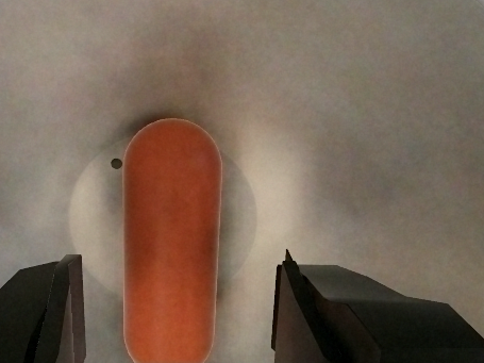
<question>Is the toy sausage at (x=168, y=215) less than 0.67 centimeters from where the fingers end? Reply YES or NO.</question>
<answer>NO</answer>
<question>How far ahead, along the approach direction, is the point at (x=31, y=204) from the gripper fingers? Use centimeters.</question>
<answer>~2.8 centimeters</answer>
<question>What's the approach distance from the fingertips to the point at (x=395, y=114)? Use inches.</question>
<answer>~0.3 inches</answer>
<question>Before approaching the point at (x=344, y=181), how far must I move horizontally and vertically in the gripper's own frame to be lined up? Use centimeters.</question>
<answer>Right 3.9 centimeters and up 1.7 centimeters</answer>
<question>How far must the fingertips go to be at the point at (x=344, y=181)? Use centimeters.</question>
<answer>~4.7 centimeters</answer>
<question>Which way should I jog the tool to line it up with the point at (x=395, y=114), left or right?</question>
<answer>Right</answer>
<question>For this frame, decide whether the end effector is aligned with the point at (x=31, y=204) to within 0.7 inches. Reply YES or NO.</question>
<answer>NO</answer>
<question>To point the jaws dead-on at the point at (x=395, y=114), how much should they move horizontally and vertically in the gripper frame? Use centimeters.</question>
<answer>Right 4.3 centimeters and up 3.7 centimeters</answer>
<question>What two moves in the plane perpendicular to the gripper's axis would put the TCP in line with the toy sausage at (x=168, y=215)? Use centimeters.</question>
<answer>Left 0.2 centimeters and up 1.6 centimeters</answer>
